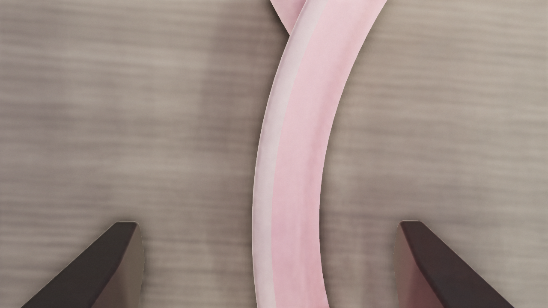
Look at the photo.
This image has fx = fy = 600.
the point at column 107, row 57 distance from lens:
5.1 inches
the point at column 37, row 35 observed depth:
5.0 inches
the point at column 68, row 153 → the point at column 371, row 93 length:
2.7 inches
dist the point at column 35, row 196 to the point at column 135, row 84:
1.3 inches
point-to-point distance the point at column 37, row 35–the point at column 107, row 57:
0.6 inches
